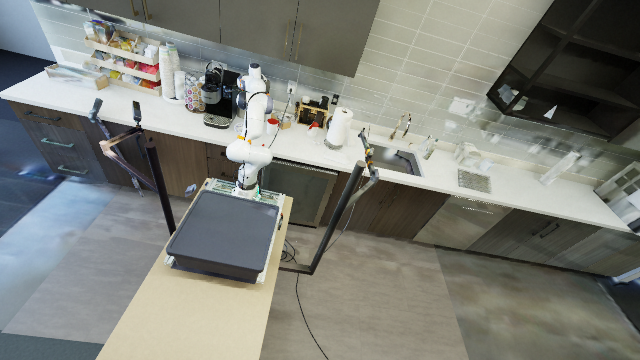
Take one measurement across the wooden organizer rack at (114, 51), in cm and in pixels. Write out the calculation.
Real size ~ 43.1 cm
Opposite edges: (115, 84), (130, 33)
Apparent size = sqrt((130 - 115)**2 + (84 - 33)**2) = 53 px
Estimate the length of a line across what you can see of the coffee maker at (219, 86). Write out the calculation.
Real size ~ 37.2 cm
Opposite edges: (217, 114), (222, 67)
Apparent size = sqrt((222 - 217)**2 + (114 - 67)**2) = 47 px
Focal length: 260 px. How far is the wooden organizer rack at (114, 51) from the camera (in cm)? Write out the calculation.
Distance from the camera = focal length * real size / apparent size = 260 * 43.1 / 53 = 211.4 cm
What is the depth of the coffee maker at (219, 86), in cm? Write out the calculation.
Distance from the camera = focal length * real size / apparent size = 260 * 37.2 / 47 = 205.8 cm
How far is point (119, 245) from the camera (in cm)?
210.2
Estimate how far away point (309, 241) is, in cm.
255.0
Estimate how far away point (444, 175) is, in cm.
235.9
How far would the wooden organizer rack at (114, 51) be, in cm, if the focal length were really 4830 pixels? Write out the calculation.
Distance from the camera = focal length * real size / apparent size = 4830 * 43.1 / 53 = 3927.8 cm
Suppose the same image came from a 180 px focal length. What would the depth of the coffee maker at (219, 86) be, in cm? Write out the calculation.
Distance from the camera = focal length * real size / apparent size = 180 * 37.2 / 47 = 142.5 cm
